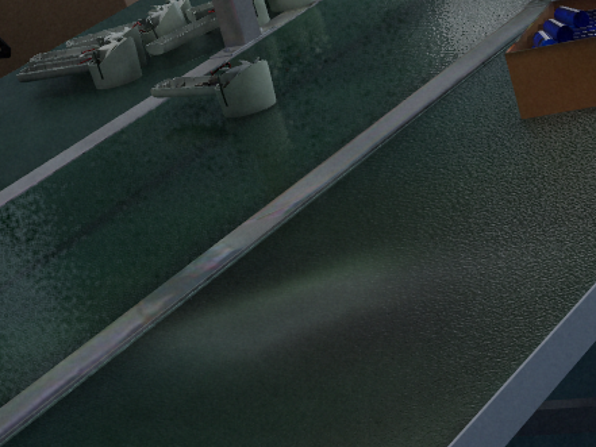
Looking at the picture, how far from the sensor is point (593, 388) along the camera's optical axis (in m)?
3.611

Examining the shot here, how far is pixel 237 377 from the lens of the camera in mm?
1810

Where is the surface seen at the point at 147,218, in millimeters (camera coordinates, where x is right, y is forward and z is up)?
(-146, 2331, 5)

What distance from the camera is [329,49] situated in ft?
9.412

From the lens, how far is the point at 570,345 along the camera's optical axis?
173.5cm

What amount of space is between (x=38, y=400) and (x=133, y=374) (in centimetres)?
7.7

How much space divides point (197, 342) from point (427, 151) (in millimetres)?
457

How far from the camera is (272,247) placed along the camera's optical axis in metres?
2.123

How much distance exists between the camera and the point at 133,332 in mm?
1975

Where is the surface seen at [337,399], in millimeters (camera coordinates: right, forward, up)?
(28, 1705, -125)

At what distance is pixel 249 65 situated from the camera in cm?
264.2

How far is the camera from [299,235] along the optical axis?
84.12 inches

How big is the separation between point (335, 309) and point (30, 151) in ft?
3.111

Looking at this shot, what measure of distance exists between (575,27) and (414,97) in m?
0.203
